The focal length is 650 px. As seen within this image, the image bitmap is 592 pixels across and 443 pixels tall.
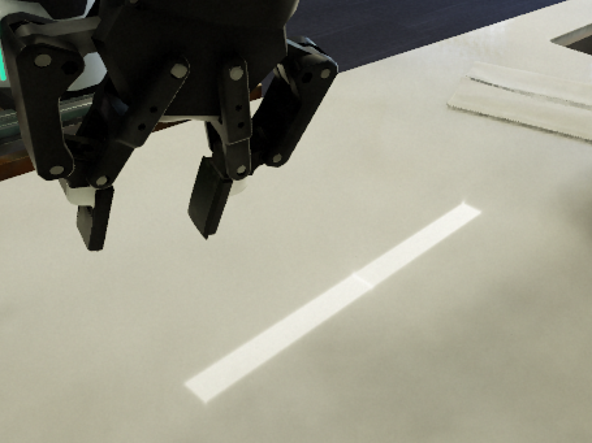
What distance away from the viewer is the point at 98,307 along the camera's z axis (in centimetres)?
38.4

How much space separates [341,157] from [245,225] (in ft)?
0.460

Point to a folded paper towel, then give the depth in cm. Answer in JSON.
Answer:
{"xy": [474, 95], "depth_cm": 71.7}

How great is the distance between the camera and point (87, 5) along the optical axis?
2.577ft

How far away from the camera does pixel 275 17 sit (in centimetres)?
23.3

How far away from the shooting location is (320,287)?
16.49 inches

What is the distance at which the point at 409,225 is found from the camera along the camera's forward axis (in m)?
0.491

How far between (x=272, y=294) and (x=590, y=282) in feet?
0.738

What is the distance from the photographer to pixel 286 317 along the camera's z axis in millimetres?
392

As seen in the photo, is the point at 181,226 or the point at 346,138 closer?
the point at 181,226

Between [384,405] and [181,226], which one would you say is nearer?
[384,405]

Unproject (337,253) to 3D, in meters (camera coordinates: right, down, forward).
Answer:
(0.029, 0.023, 0.451)

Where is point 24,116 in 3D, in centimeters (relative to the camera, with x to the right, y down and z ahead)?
(-10.0, -3.9, 23.8)

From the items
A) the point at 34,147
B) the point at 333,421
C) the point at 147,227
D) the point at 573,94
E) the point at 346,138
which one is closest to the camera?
the point at 34,147

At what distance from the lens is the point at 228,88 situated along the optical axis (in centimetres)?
26.6

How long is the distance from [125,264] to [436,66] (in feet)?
1.690

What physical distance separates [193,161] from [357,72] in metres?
0.290

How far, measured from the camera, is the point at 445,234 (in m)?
0.485
